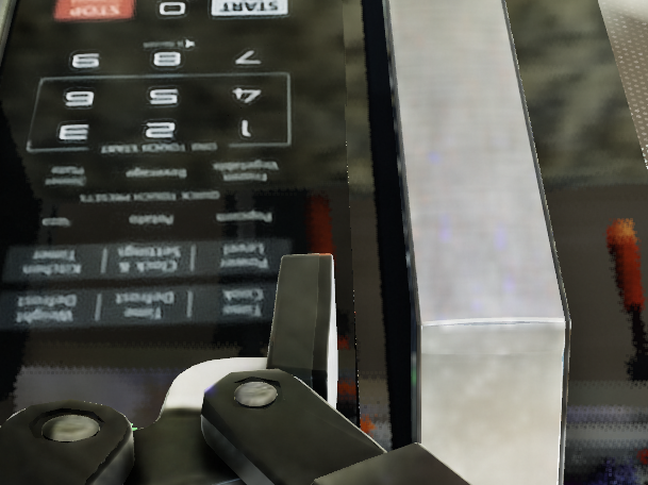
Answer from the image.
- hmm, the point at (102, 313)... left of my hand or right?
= left
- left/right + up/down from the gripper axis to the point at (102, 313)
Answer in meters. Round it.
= left: 0.08, down: 0.03
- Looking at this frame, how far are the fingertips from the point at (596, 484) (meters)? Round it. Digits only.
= 0.05
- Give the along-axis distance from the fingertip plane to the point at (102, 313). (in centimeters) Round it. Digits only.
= 5
